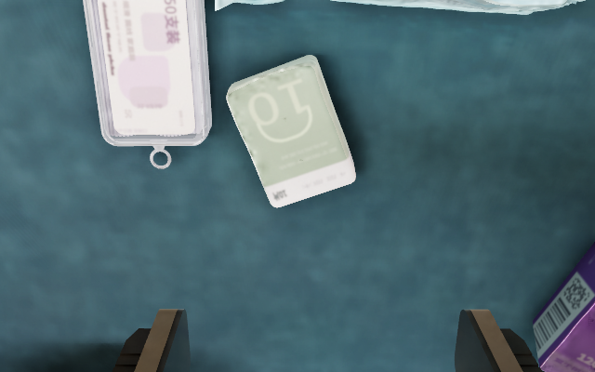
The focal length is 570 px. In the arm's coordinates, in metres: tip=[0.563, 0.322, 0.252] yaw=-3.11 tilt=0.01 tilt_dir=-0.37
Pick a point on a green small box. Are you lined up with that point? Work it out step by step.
Green small box: pixel (302, 147)
Where the gripper would land: (314, 151)
Gap right in the image ≈ -0.006 m
Gap up in the image ≈ 0.001 m
Image right, in the arm's axes = (cos(yaw), sin(yaw)) = (cos(-3.11), sin(-3.11)) = (-1.000, -0.032)
Image up, in the arm's axes = (-sin(yaw), cos(yaw)) = (0.032, -1.000)
Move = gap right × image right + gap up × image up = -0.006 × (-1.000, -0.032) + 0.001 × (0.032, -1.000) = (0.006, -0.001) m
New position = tip + move = (0.563, 0.322) + (0.006, -0.001) = (0.569, 0.321) m
Distance to move = √(0.006² + (-0.001)²) = 0.006 m
Lined up (within 0.02 m)? 0.006 < 0.02, so yes
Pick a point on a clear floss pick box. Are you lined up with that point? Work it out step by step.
Clear floss pick box: pixel (173, 65)
Where the gripper would land: (314, 151)
Gap right in the image ≈ -0.073 m
Gap up in the image ≈ 0.046 m
Image right, in the arm's axes = (cos(yaw), sin(yaw)) = (cos(-3.11), sin(-3.11)) = (-1.000, -0.032)
Image up, in the arm's axes = (-sin(yaw), cos(yaw)) = (0.032, -1.000)
Move = gap right × image right + gap up × image up = -0.073 × (-1.000, -0.032) + 0.046 × (0.032, -1.000) = (0.074, -0.044) m
New position = tip + move = (0.563, 0.322) + (0.074, -0.044) = (0.637, 0.278) m
Distance to move = √(0.074² + (-0.044)²) = 0.086 m
Lined up (within 0.02 m)? 0.086 ≥ 0.02, so no
